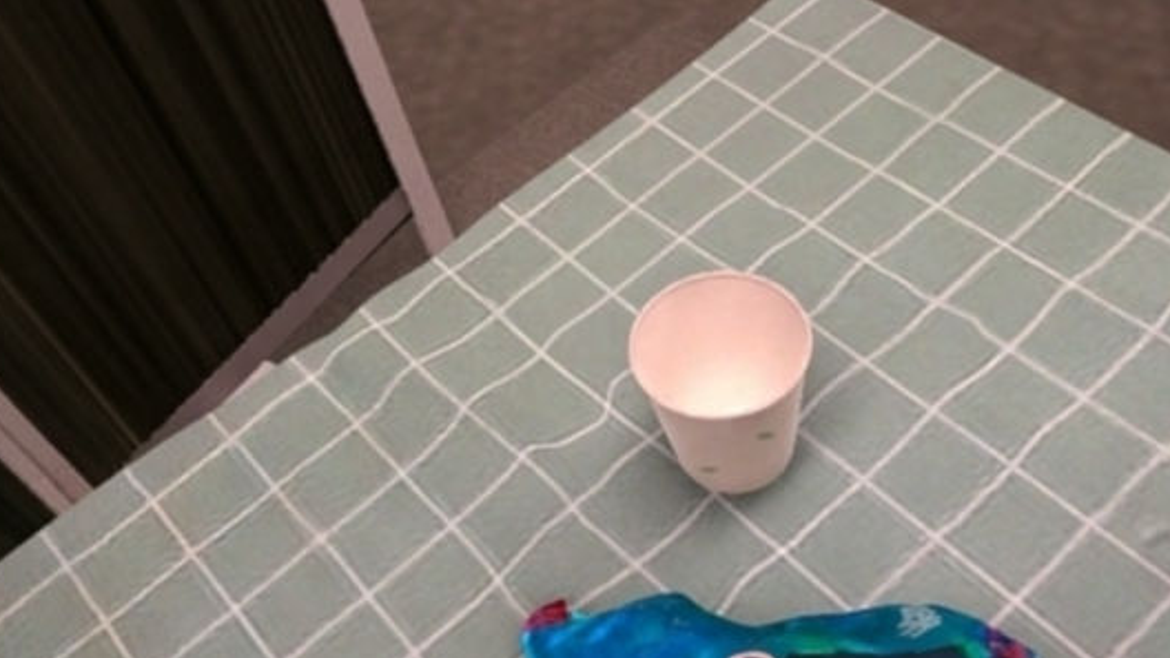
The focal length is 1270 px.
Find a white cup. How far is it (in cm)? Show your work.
Position in the image: (725, 353)
Edges: (695, 480), (733, 273)
Apparent span = √((733 − 695)² + (480 − 273)²) = 210 px
True span ≈ 9.2 cm
Distance from the camera = focal length × true span ÷ apparent span = 1270 × 9.2 ÷ 210 = 55.6 cm
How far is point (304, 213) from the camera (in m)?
1.444
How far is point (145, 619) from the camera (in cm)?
57.3
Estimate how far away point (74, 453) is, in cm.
133.6
